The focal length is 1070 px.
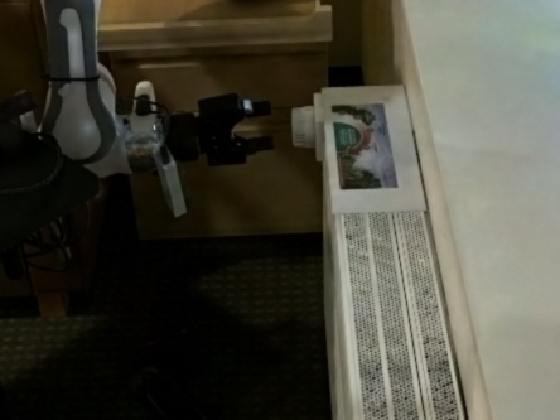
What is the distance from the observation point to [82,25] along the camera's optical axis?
4.501 ft

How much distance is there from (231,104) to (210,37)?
138 mm

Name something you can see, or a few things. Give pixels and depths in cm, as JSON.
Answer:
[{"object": "white ridged knob", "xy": [307, 120], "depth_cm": 157.2}]

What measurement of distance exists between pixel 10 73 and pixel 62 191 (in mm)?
599

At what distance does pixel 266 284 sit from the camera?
2.179 meters

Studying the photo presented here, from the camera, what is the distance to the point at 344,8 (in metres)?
2.504

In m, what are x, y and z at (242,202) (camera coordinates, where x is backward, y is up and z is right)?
(-2.112, 0.015, -0.073)

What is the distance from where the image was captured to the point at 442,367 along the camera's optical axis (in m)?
1.164

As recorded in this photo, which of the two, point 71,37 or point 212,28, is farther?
point 212,28

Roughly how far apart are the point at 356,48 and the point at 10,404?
3.855ft

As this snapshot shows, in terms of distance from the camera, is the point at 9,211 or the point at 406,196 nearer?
the point at 9,211

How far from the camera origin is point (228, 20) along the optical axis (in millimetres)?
1600

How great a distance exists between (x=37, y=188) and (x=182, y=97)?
76.9cm

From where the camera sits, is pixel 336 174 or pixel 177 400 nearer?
pixel 336 174

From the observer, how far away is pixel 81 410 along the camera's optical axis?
1.938 metres

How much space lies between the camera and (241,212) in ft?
6.981

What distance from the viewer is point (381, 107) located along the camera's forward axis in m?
1.561

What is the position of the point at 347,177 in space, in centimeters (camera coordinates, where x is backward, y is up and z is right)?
(-143.2, 4.4, 9.0)
